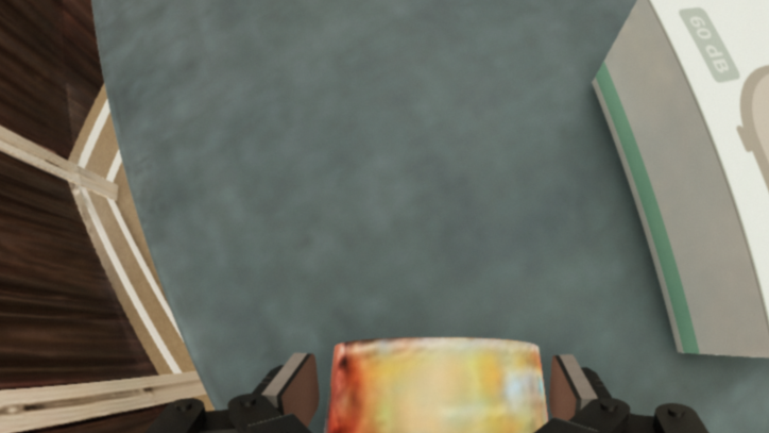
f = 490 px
State the lateral offset of the product box at pixel (763, 93) with respect to the gripper tips. Reply in plain English.
The left/right displacement of the product box at pixel (763, 93) relative to the tool tip is 0.138 m right.
Which way should the end effector shift to line up with the point at (679, 270), left or right? Reply in plain English.
The point at (679, 270) is positioned to the gripper's right.
Give me the fingertip distance to the point at (284, 186). Reply in plain English.
The distance from the fingertips to the point at (284, 186) is 0.142 m.
